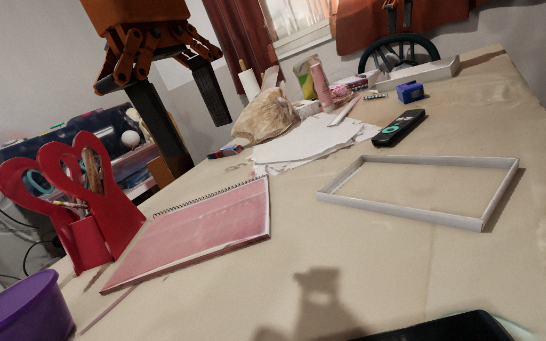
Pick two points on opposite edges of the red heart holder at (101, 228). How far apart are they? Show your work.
Real size ≈ 23.9 cm
Edge pixels: (40, 147), (107, 262)
Size in the image = √((107 - 40)² + (262 - 147)²) = 133 px
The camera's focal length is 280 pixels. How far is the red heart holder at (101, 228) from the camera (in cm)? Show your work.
Distance = focal length · real size / size in the image = 280 · 23.9 / 133 = 50.3 cm
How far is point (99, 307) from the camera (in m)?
0.411
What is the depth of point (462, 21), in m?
1.256
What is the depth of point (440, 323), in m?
0.202
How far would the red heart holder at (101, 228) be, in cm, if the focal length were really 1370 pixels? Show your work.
Distance = focal length · real size / size in the image = 1370 · 23.9 / 133 = 246.2 cm
